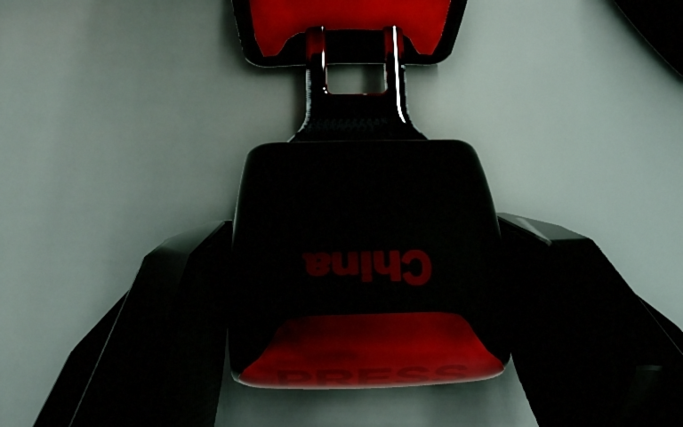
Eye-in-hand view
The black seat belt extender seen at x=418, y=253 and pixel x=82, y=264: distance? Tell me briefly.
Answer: Close to 7.7 cm.
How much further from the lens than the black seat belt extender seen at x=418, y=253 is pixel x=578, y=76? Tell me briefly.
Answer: Depth difference is 4.6 cm.
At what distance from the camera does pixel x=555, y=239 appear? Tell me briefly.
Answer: Pixel x=555, y=239 sits about 8.0 cm away.
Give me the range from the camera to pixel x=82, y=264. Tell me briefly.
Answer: The depth is 11.6 cm.
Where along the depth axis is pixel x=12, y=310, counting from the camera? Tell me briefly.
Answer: Its depth is about 11.3 cm.
